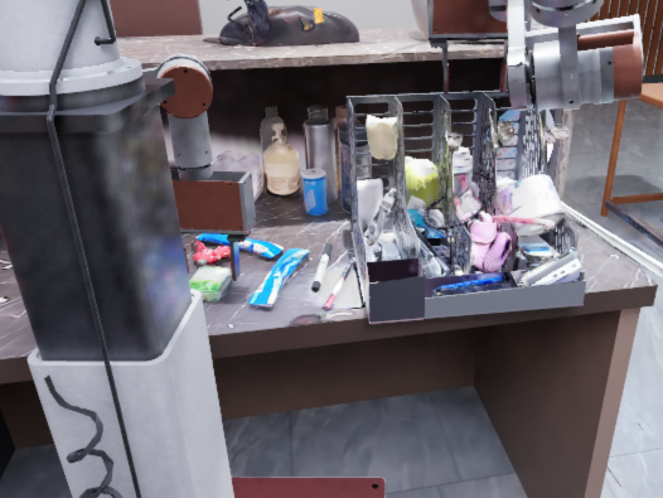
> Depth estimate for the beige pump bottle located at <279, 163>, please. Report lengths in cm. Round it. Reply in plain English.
The beige pump bottle located at <279, 163> lies at roughly 121 centimetres from the camera.
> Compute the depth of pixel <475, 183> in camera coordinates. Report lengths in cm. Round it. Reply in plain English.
Relative to the camera, pixel <475, 183> sits at a depth of 105 centimetres.
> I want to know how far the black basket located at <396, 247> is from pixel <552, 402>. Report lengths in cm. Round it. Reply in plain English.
A straight line from the black basket located at <396, 247> to pixel <552, 402> would be 54 centimetres long.
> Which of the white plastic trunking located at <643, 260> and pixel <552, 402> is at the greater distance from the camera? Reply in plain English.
Between pixel <552, 402> and the white plastic trunking located at <643, 260>, the one that lies farther from the camera is pixel <552, 402>.
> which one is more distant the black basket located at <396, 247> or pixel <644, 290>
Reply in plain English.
Of the black basket located at <396, 247> and pixel <644, 290>, the one sitting further away is the black basket located at <396, 247>.
